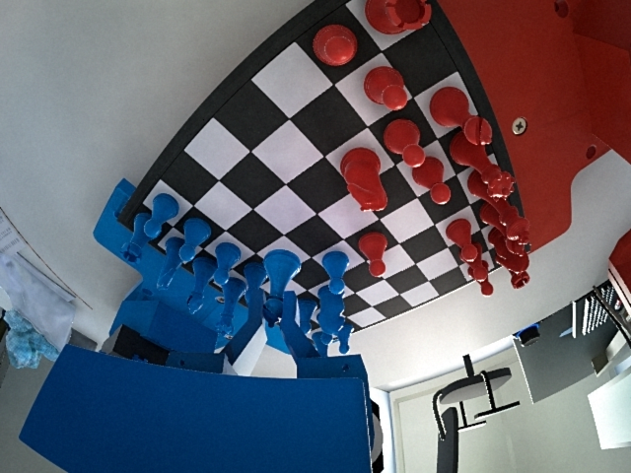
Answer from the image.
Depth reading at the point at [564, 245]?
That's 6.8 in.
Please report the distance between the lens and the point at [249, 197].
Estimated at 5.1 in.
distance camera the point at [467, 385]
The depth is 51.5 in.
